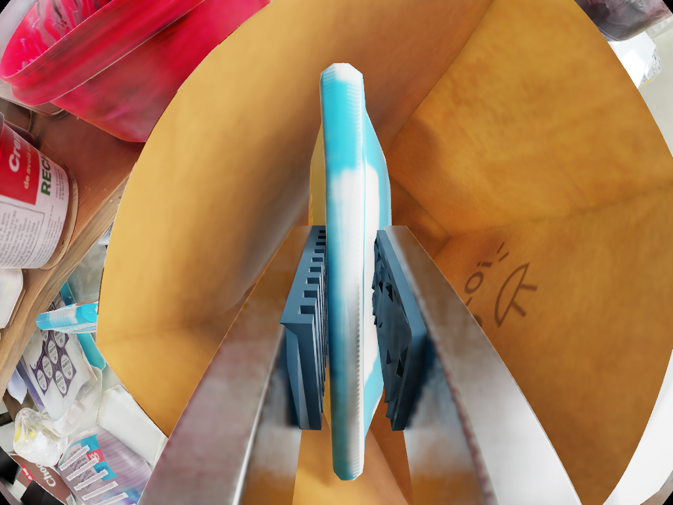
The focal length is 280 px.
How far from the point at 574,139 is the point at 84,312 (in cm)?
35.1

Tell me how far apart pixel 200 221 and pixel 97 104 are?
0.421 ft

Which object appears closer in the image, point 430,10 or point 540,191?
point 430,10

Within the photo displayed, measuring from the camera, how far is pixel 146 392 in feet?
0.128

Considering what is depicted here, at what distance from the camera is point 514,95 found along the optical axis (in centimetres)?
10.4

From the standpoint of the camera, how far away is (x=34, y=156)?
12.5cm

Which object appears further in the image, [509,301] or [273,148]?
[509,301]

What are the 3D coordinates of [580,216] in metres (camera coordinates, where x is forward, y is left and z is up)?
(0.115, -0.134, 0.020)

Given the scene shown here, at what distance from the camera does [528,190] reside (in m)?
0.140

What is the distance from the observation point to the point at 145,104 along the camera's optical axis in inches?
4.97

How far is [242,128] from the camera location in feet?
0.223

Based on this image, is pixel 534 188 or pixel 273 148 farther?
pixel 534 188

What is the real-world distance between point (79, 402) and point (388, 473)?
16.24 inches

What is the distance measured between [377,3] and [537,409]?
16.9cm

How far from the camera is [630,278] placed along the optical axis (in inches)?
2.83

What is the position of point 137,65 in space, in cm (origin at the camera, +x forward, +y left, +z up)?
(9.4, 9.9, 9.2)

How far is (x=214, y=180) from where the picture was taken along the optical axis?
0.229ft
